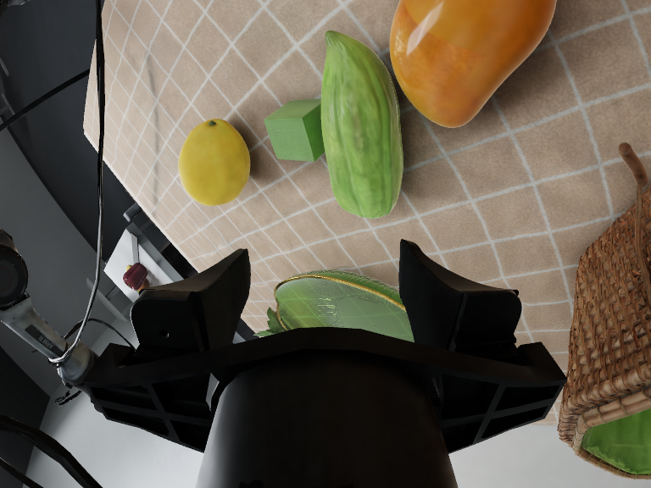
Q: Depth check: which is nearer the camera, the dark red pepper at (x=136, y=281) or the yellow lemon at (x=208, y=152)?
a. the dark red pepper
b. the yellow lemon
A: b. the yellow lemon
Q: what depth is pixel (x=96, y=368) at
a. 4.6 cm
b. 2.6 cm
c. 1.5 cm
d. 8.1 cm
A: d. 8.1 cm
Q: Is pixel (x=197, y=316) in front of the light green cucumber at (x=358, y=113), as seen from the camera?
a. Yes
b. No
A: a. Yes
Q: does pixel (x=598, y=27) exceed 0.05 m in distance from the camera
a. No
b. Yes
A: b. Yes
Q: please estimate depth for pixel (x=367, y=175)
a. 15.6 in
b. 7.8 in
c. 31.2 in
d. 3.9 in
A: b. 7.8 in
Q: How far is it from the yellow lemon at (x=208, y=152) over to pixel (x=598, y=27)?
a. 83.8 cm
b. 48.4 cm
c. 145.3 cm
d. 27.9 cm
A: d. 27.9 cm
